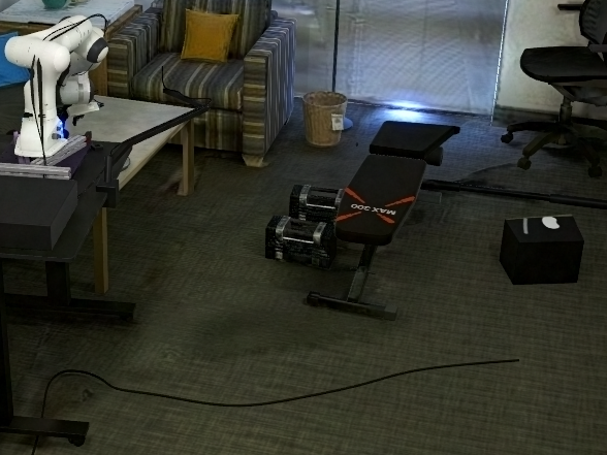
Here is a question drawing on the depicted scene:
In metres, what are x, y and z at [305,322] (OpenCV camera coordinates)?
(0.006, 0.389, 4.813)

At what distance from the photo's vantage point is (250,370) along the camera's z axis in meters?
4.473

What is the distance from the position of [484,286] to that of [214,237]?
1.259 meters

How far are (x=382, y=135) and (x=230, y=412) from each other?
187.8 cm

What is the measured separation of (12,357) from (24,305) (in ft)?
0.927

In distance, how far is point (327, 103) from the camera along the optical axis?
21.663ft

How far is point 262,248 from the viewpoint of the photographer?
17.667ft

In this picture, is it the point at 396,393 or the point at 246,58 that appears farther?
the point at 246,58

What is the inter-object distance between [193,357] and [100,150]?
874mm

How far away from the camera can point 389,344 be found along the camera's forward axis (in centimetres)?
469.5

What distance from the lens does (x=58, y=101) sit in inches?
186.99

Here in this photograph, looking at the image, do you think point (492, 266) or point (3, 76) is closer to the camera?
point (492, 266)

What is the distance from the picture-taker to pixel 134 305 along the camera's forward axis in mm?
4714

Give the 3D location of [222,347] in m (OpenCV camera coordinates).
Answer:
(-0.319, 0.471, 4.613)

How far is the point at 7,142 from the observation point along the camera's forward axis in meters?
4.439

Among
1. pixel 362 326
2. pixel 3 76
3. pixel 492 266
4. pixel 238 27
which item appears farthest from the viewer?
pixel 238 27

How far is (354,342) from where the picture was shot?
4696mm
